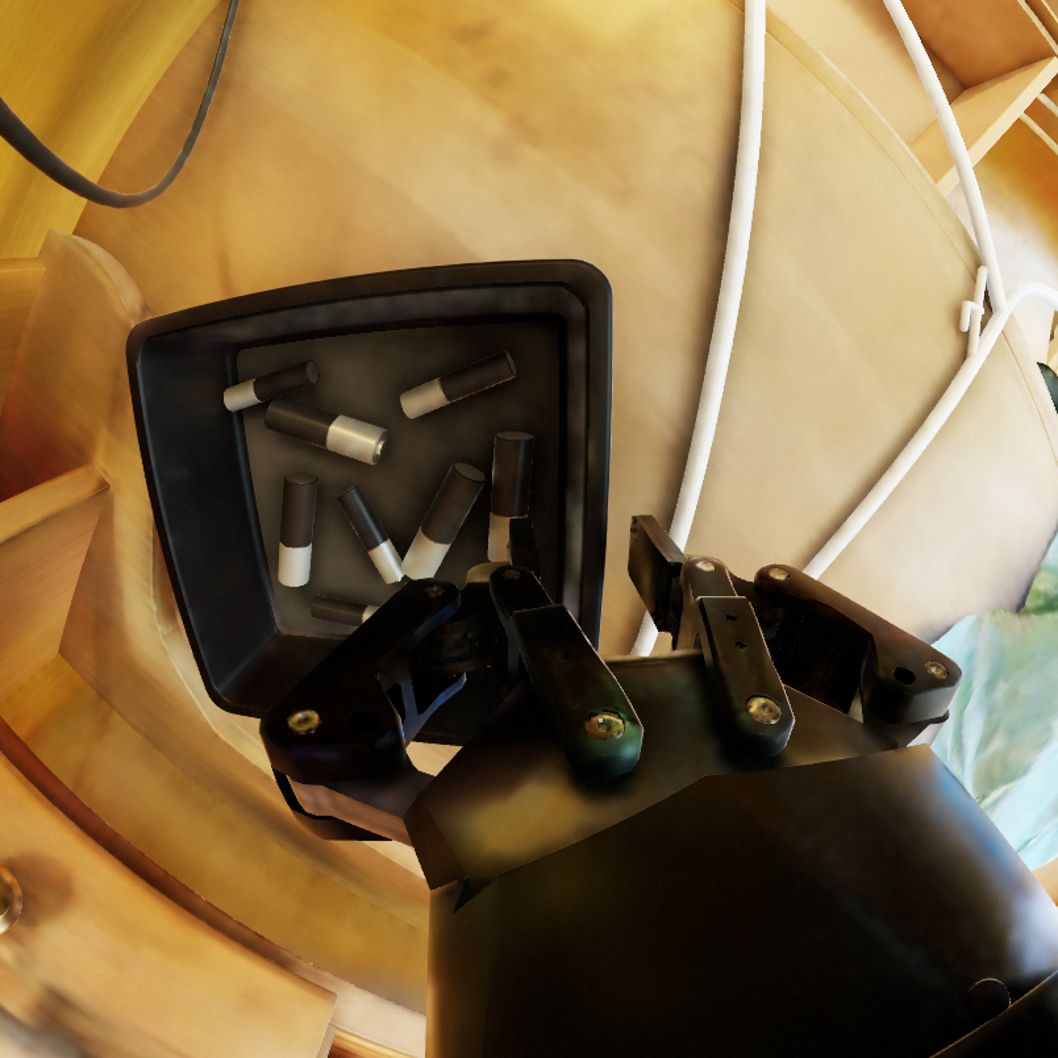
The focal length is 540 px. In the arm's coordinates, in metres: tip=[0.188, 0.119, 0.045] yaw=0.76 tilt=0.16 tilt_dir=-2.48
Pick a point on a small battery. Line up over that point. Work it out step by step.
Small battery: pixel (371, 537)
Where the gripper would land: (580, 530)
Offset right in the image ≈ -0.082 m
Offset up in the image ≈ -0.013 m
Image right, in the arm's axes = (cos(yaw), sin(yaw)) = (cos(0.76), sin(0.76)) = (0.725, 0.689)
Image up, in the arm's axes = (-sin(yaw), cos(yaw)) = (-0.689, 0.725)
Move = offset right × image right + offset up × image up = -0.082 × (0.725, 0.689) + (-0.013) × (-0.689, 0.725) = (-0.050, -0.066) m
New position = tip + move = (0.188, 0.119) + (-0.050, -0.066) = (0.138, 0.053) m
Distance to move = √((-0.050)² + (-0.066)²) = 0.083 m
Lined up before the move (within 0.02 m)? 0.083 ≥ 0.02, so no
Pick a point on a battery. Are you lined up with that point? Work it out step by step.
Battery: pixel (295, 533)
Where the gripper would land: (580, 530)
Offset right in the image ≈ -0.116 m
Offset up in the image ≈ -0.011 m
Image right, in the arm's axes = (cos(yaw), sin(yaw)) = (cos(0.76), sin(0.76)) = (0.725, 0.689)
Image up, in the arm's axes = (-sin(yaw), cos(yaw)) = (-0.689, 0.725)
Move = offset right × image right + offset up × image up = -0.116 × (0.725, 0.689) + (-0.011) × (-0.689, 0.725) = (-0.077, -0.088) m
New position = tip + move = (0.188, 0.119) + (-0.077, -0.088) = (0.111, 0.031) m
Distance to move = √((-0.077)² + (-0.088)²) = 0.117 m
Lined up (within 0.02 m)? 0.117 ≥ 0.02, so no
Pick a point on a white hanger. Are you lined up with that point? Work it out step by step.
White hanger: pixel (748, 163)
Where the gripper would land: (580, 530)
Offset right in the image ≈ 0.061 m
Offset up in the image ≈ 0.134 m
Image right, in the arm's axes = (cos(yaw), sin(yaw)) = (cos(0.76), sin(0.76)) = (0.725, 0.689)
Image up, in the arm's axes = (-sin(yaw), cos(yaw)) = (-0.689, 0.725)
Move = offset right × image right + offset up × image up = 0.061 × (0.725, 0.689) + 0.134 × (-0.689, 0.725) = (-0.048, 0.139) m
New position = tip + move = (0.188, 0.119) + (-0.048, 0.139) = (0.140, 0.258) m
Distance to move = √((-0.048)² + 0.139²) = 0.147 m
Lined up (within 0.02 m)? 0.147 ≥ 0.02, so no
